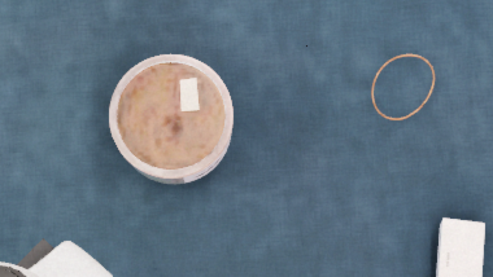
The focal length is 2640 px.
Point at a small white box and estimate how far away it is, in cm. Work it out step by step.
Pixel: (465, 255)
Opposite edges: (438, 247), (483, 250)
Apparent size = sqrt((483 - 438)^2 + (250 - 247)^2) = 45 px
Physical size ≈ 3.0 cm
Distance = focal length * physical size / apparent size = 2640 * 3.0 / 45 = 176.0 cm
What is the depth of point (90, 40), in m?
1.85
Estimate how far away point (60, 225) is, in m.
1.82
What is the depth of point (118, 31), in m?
1.85
